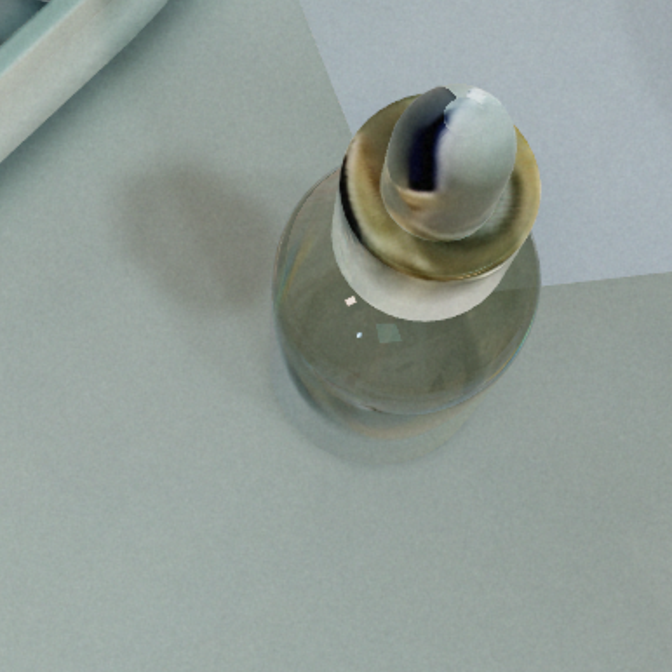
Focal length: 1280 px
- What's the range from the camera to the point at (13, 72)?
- 22.4 cm
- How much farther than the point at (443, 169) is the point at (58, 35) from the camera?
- 8.6 cm
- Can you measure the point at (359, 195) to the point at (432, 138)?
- 2.0 cm
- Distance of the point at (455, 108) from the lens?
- 14.0 cm
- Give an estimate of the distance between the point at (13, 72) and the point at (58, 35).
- 1.1 cm
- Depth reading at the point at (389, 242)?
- 15.8 cm
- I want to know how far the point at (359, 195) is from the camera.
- 15.9 cm
